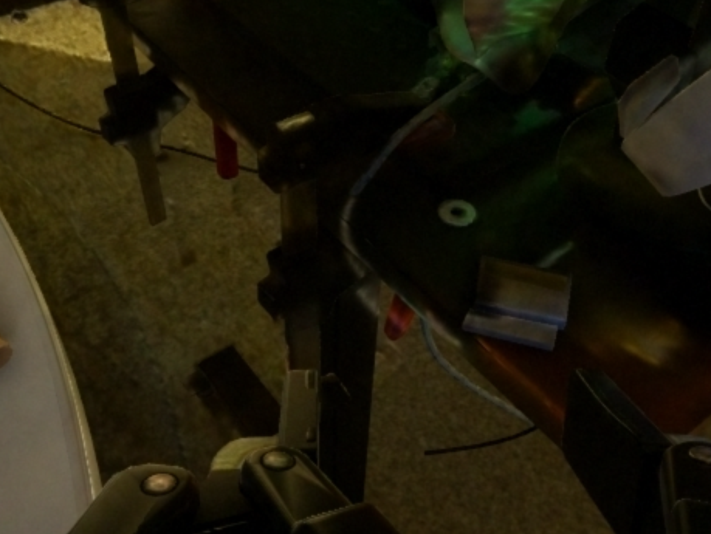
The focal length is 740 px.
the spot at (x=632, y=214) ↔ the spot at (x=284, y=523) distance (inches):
11.8
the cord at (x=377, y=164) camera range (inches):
14.9
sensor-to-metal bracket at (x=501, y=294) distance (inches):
13.0
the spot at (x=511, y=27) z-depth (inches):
14.3
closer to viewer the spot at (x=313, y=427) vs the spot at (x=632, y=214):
spot at (x=313, y=427)
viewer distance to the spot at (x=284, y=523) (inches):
4.0
